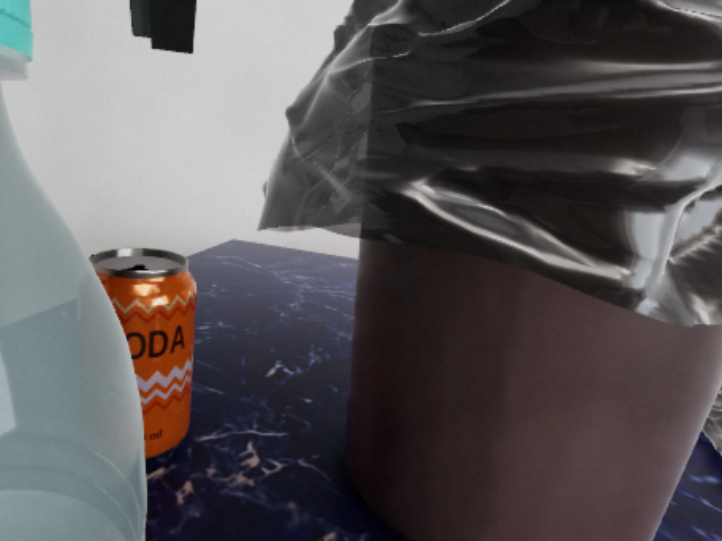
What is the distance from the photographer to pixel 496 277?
0.619 feet

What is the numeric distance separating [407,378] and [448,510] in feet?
0.199

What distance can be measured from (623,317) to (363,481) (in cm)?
15.2

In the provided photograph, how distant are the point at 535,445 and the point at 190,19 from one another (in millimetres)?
196

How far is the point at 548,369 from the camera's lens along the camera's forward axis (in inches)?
7.55

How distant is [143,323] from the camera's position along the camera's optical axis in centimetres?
22.5

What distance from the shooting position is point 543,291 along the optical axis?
0.185 meters

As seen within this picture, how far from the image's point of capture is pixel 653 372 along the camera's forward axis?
194 mm

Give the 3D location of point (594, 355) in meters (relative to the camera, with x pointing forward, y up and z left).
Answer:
(0.189, -0.031, -0.082)

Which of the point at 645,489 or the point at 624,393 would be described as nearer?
the point at 624,393

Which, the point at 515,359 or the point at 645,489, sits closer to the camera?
the point at 515,359

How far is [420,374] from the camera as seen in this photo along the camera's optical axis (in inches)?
8.45

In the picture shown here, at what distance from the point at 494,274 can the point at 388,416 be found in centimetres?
9.1

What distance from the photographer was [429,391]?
21.3 cm

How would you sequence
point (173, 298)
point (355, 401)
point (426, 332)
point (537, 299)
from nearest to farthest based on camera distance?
point (537, 299) → point (426, 332) → point (173, 298) → point (355, 401)

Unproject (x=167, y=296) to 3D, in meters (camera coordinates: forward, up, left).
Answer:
(0.231, -0.014, 0.105)

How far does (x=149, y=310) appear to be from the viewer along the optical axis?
0.737ft

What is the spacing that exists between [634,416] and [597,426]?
0.53 inches

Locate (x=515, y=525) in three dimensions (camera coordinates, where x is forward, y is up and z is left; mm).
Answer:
(213, -108, -62)

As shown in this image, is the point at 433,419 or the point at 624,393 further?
the point at 433,419

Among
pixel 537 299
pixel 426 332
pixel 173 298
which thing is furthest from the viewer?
pixel 173 298

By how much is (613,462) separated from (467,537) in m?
0.069

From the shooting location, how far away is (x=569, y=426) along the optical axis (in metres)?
0.198
